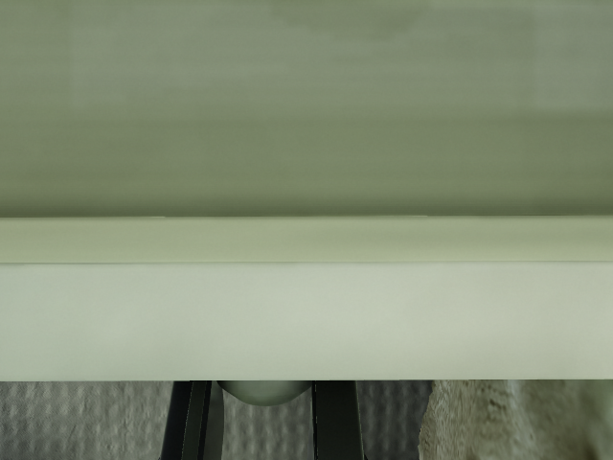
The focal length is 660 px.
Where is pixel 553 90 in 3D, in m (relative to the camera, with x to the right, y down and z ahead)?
(0.051, -0.029, 0.138)

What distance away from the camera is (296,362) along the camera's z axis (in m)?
0.069

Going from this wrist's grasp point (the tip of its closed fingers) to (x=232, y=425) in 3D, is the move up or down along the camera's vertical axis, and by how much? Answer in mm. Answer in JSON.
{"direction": "down", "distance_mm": 192}

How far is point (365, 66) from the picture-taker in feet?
0.448

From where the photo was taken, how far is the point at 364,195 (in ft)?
0.456

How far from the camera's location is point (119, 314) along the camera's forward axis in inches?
2.69

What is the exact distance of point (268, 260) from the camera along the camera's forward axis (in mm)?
70

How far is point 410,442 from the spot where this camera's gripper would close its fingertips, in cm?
67.3

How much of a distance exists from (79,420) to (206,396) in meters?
0.701

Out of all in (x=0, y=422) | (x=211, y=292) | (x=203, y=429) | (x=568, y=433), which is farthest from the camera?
(x=0, y=422)

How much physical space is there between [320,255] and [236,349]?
14 mm

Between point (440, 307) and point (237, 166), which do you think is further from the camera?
point (237, 166)

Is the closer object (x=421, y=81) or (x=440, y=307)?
(x=440, y=307)

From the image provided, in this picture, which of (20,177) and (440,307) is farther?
(20,177)

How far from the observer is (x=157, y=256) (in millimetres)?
73

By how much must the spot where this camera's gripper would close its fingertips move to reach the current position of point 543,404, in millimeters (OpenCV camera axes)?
(56, 10, 25)

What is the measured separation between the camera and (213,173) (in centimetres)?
13.8

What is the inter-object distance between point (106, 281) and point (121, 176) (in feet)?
0.241

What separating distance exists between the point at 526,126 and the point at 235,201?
0.063 metres

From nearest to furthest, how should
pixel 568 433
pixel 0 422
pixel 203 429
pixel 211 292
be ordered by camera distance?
1. pixel 211 292
2. pixel 203 429
3. pixel 568 433
4. pixel 0 422

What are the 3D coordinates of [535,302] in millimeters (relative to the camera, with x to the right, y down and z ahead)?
(24, 8, 69)

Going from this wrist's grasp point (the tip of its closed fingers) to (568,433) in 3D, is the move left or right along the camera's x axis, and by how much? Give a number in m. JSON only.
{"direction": "right", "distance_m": 0.058}

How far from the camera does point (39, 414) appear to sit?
0.727m

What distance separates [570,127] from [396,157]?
3.7 centimetres

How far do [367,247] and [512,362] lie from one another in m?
0.022

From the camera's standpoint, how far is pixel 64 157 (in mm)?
137

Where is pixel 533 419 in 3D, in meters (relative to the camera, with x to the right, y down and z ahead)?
(0.049, 0.041, 0.144)
